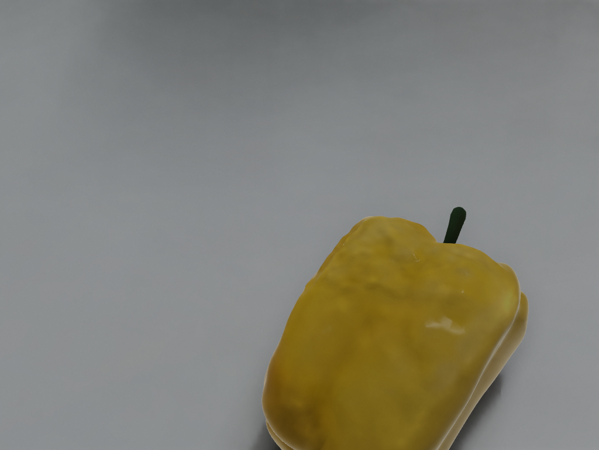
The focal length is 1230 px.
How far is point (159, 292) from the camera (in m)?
0.46
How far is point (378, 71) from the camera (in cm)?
52.8
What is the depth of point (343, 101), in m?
0.52
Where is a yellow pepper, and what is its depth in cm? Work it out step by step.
Pixel: (362, 324)
Edges: (306, 284), (478, 400)
Size in pixels = √((478 - 306)² + (400 - 284)²) = 207 px
Actual size ≈ 6.8 cm
Depth = focal length × actual size / size in pixels = 1230 × 6.8 / 207 = 40.4 cm
